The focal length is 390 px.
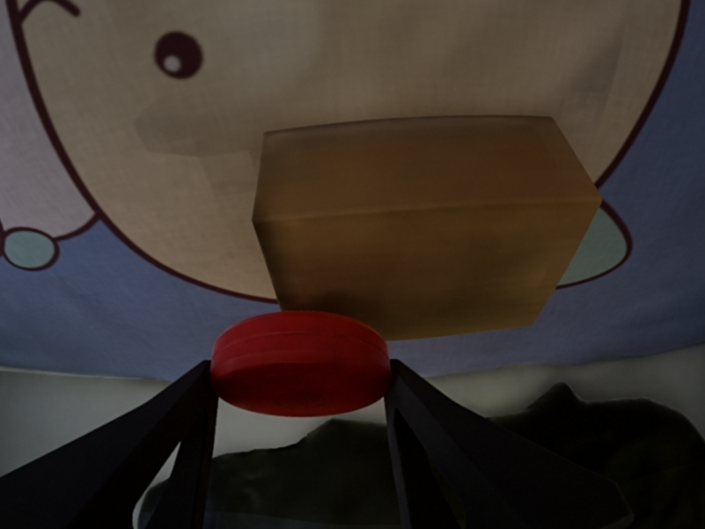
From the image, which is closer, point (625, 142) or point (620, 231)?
point (625, 142)

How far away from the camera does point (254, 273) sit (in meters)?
0.156

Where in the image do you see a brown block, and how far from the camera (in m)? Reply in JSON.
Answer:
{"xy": [343, 241], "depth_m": 0.091}

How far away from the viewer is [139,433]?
57mm

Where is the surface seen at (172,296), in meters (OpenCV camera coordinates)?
(-0.083, 0.015, 0.166)

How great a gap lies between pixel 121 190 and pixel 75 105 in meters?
0.036

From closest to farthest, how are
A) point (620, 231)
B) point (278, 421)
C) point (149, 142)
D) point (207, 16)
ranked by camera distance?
1. point (207, 16)
2. point (149, 142)
3. point (620, 231)
4. point (278, 421)

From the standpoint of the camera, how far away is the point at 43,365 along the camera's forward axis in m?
0.235

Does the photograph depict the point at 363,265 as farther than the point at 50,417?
No

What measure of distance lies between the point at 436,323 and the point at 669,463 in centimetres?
18.2

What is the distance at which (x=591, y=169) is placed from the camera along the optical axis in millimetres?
119

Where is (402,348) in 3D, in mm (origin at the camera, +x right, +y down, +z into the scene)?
(28, 47, 211)

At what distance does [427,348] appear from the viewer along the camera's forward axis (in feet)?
0.696

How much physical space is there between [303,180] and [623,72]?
102 mm

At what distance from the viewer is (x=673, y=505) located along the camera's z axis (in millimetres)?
137

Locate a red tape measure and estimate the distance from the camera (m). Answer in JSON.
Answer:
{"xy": [355, 374], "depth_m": 0.092}

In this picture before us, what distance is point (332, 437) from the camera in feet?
0.686

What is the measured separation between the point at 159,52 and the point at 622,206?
172 millimetres

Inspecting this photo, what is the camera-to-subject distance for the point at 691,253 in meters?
0.162
